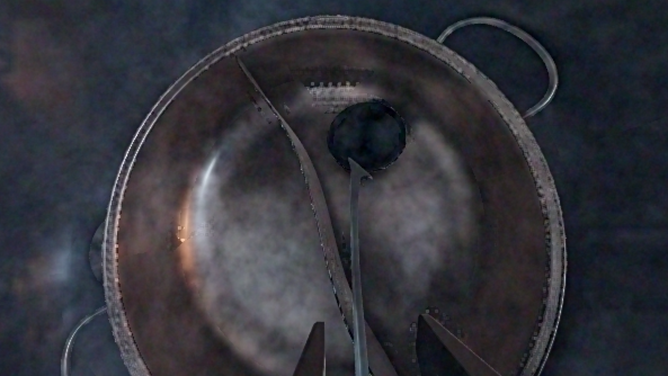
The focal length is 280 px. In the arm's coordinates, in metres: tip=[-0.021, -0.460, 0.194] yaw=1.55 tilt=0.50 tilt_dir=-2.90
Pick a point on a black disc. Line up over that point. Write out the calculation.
Black disc: at (384, 131)
Where the gripper would land: (367, 260)
Offset right in the image ≈ 0.021 m
Offset up in the image ≈ 0.112 m
Image right, in the arm's axes = (cos(yaw), sin(yaw)) = (cos(1.55), sin(1.55)) = (0.021, 1.000)
Image up, in the arm's axes = (-sin(yaw), cos(yaw)) = (-1.000, 0.021)
Move = offset right · image right + offset up · image up = 0.021 · (0.021, 1.000) + 0.112 · (-1.000, 0.021) = (-0.112, 0.023) m
Target = tip + move = (-0.021, -0.460) + (-0.112, 0.023) = (-0.133, -0.437) m
Length of the move = √((-0.112)² + 0.023²) = 0.114 m
Already lined up (within 0.02 m)? 0.114 ≥ 0.02, so no
